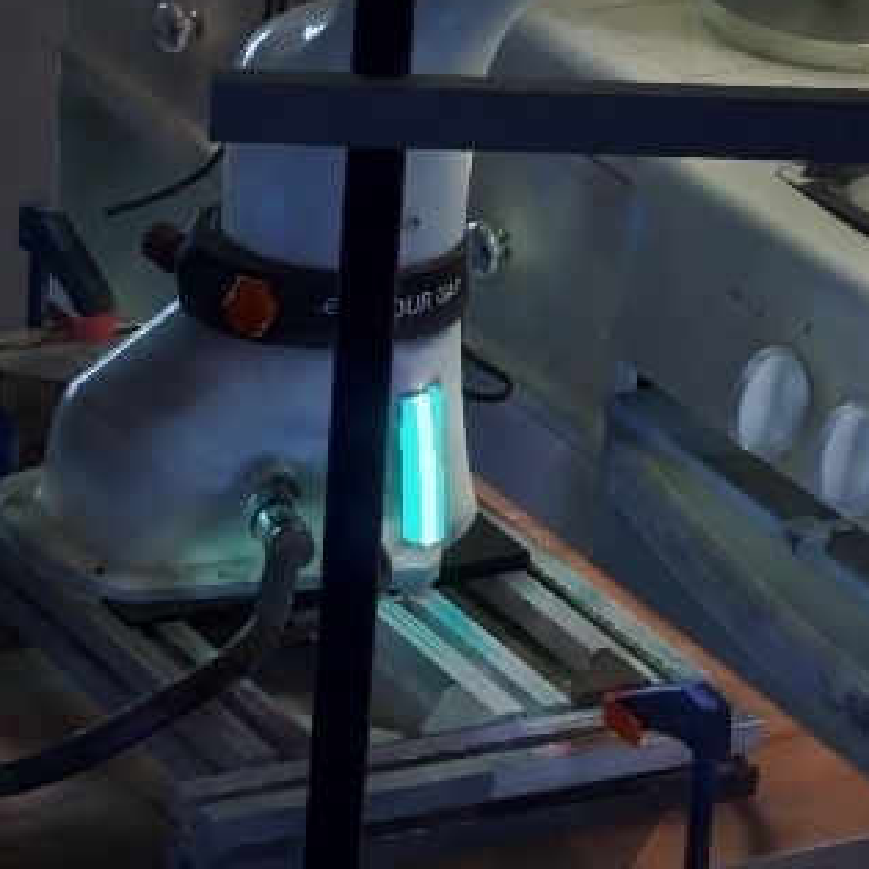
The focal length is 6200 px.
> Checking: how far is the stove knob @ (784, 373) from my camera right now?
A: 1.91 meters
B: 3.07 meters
B
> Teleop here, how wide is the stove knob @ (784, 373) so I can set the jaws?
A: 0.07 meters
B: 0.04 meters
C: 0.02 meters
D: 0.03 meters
B
